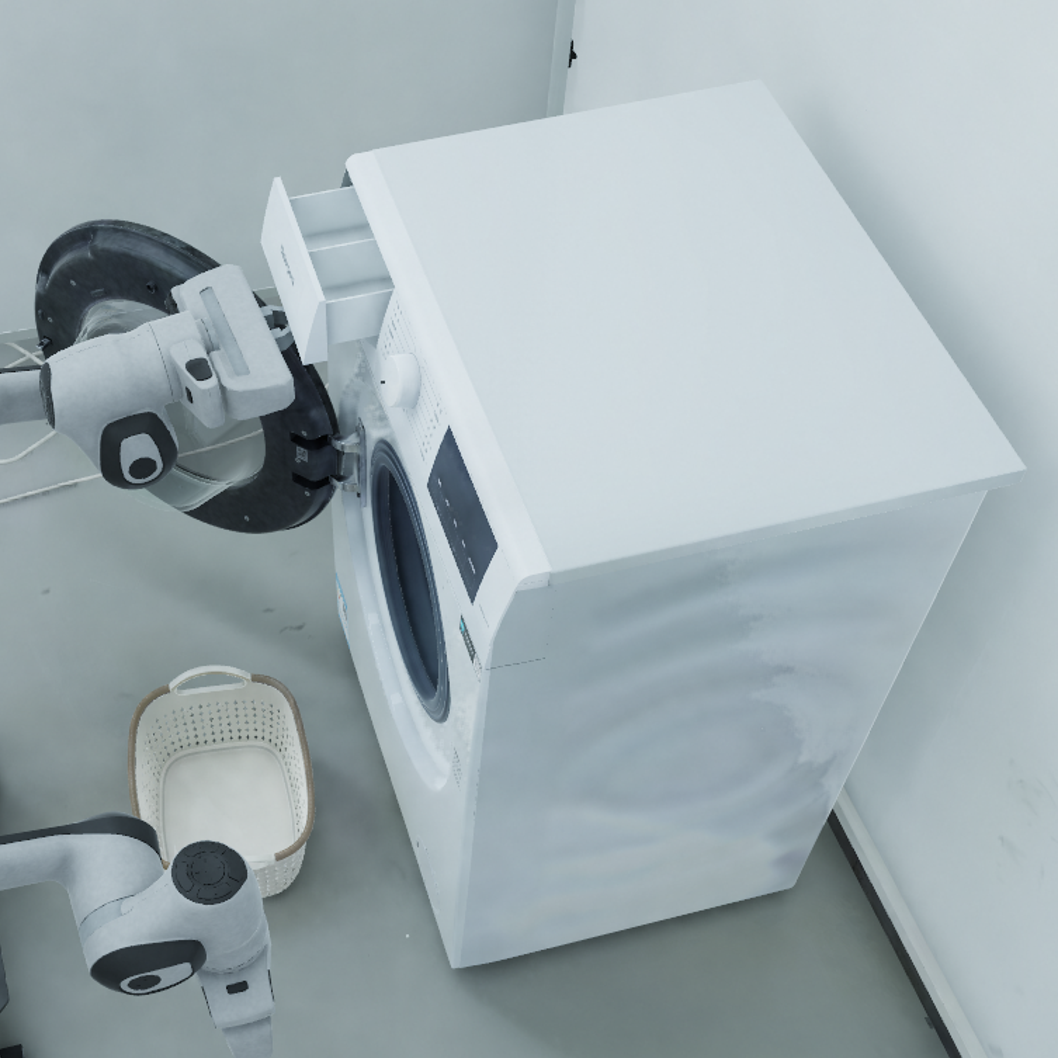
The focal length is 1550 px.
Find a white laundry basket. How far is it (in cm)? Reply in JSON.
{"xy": [208, 787], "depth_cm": 220.7}
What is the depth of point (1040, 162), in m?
1.403
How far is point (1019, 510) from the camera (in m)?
1.559
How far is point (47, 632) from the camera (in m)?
2.384
